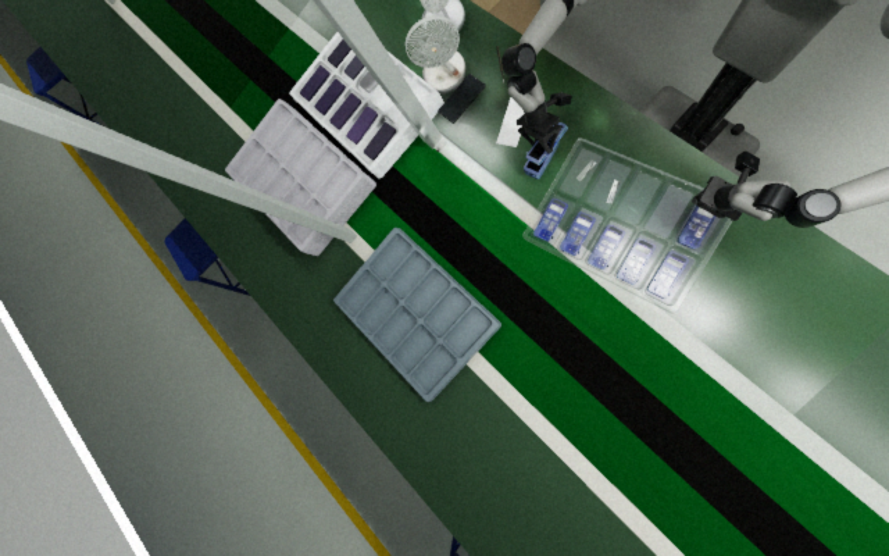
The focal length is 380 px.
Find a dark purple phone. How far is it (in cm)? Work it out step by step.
Location: (341, 117)
Endpoints: (333, 126), (356, 97)
Apparent span = sqrt((356 - 333)**2 + (126 - 97)**2) = 37 px
Physical span ~ 13.0 cm
Depth = focal length * physical span / apparent span = 380 * 13.0 / 37 = 133.5 cm
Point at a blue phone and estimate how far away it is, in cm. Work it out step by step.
Location: (603, 245)
Endpoints: (595, 266), (616, 227)
Apparent span = sqrt((616 - 595)**2 + (266 - 227)**2) = 44 px
Physical span ~ 12.9 cm
Depth = focal length * physical span / apparent span = 380 * 12.9 / 44 = 111.4 cm
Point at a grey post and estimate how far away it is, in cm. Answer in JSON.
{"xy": [357, 24], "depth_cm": 74.7}
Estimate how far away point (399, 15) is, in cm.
137.4
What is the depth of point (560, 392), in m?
1.110
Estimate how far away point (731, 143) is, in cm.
154.8
